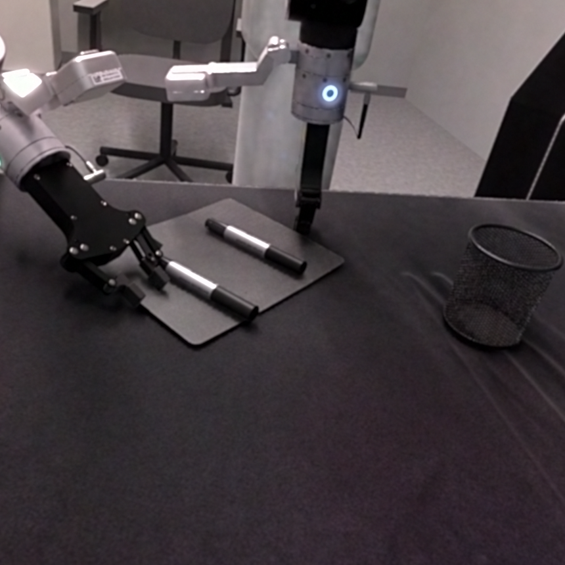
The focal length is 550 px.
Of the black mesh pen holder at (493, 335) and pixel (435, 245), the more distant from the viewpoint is pixel (435, 245).
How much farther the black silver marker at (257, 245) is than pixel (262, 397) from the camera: 164 mm.
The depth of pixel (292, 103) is 587 mm.
